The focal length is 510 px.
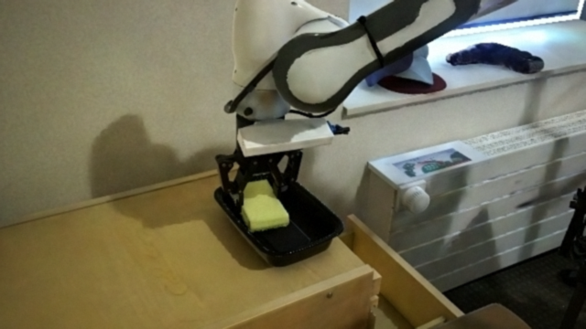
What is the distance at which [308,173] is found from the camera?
1270 millimetres

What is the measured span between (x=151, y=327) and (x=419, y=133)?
929 millimetres

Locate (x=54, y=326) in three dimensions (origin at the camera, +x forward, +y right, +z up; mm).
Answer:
(677, -314, -214)

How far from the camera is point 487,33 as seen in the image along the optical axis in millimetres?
1815

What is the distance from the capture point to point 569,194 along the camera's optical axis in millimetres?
1636

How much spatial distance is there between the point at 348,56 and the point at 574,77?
1.262m

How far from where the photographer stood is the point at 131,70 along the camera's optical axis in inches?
37.92

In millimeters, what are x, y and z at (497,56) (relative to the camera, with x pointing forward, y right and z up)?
(1489, 592, 314)

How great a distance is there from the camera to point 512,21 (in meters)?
1.815

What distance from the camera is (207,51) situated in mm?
1012

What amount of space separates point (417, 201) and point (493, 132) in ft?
1.461

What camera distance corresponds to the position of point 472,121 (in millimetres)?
1454

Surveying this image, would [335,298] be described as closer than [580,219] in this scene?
Yes

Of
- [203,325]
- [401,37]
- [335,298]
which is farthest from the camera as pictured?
[335,298]

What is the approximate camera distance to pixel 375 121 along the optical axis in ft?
4.239

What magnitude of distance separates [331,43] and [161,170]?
60.3cm

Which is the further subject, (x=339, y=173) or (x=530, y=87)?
(x=530, y=87)
